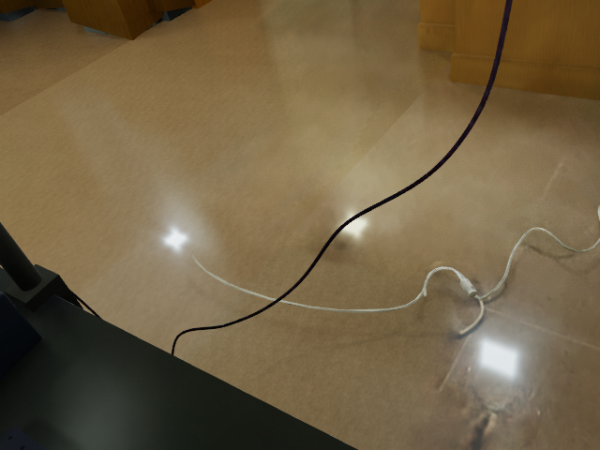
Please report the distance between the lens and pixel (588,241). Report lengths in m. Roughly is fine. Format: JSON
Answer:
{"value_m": 1.8}
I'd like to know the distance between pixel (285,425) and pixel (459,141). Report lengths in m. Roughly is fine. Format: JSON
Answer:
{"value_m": 0.3}
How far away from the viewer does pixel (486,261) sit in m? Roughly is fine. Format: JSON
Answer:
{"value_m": 1.8}
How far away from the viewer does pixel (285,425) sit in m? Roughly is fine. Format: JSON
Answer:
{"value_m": 0.6}
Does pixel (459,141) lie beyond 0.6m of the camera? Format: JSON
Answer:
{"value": false}
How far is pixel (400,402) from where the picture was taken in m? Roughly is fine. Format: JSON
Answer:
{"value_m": 1.5}
